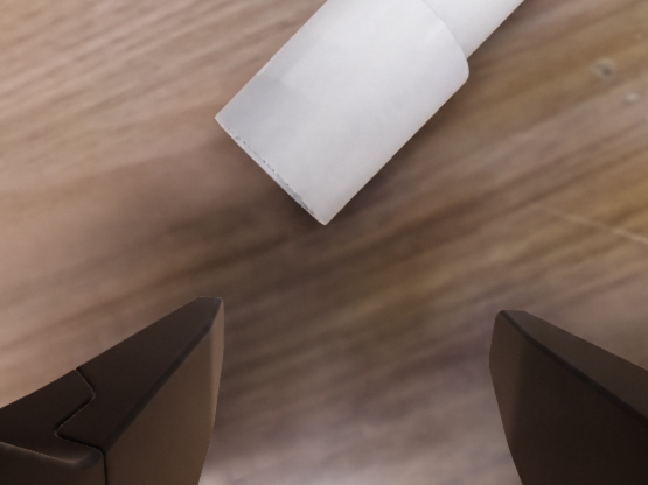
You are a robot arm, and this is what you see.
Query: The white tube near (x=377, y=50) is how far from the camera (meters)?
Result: Around 0.133 meters
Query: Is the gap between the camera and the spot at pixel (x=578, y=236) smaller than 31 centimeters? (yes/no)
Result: Yes
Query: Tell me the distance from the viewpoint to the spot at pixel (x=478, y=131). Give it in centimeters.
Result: Around 16.3 centimeters
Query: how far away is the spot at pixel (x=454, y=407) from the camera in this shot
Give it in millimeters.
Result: Around 155 millimeters
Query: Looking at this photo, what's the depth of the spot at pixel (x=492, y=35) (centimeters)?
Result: Around 16.6 centimeters
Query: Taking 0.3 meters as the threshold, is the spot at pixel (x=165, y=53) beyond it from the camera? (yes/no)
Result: No
